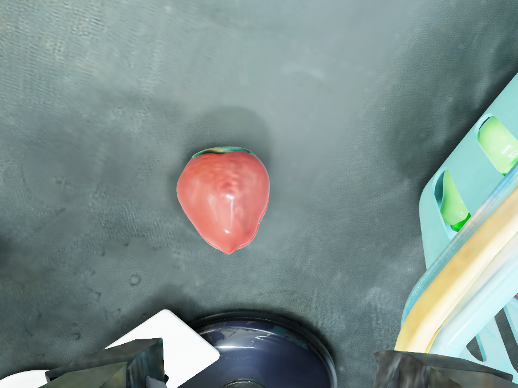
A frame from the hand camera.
- Could you tell me how far to the left or right point (290, 61) is from the fingers in centimeters? Round it. Answer in JSON. Positive means right.
- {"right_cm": 2}
- Could you tell me how far to the left or right point (140, 108) is from the fingers in centimeters? Round it. Answer in JSON. Positive means right.
- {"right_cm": -6}
- Could you tell me how far to the left or right point (115, 52) is from the fingers in centimeters? Round it. Answer in JSON. Use signs: + is right.
- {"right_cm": -7}
- gripper-frame offset to the red fruit located at (220, 176) in centimeters? Round it. Answer in JSON. Use signs: + is right and down and forward.
- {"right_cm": -1, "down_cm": -3, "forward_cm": 12}
- What is the vertical displacement of point (290, 61) from the gripper axis in the tool frame in centimeters? Round it. Answer in JSON. Use signs: + is down.
- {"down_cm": -9}
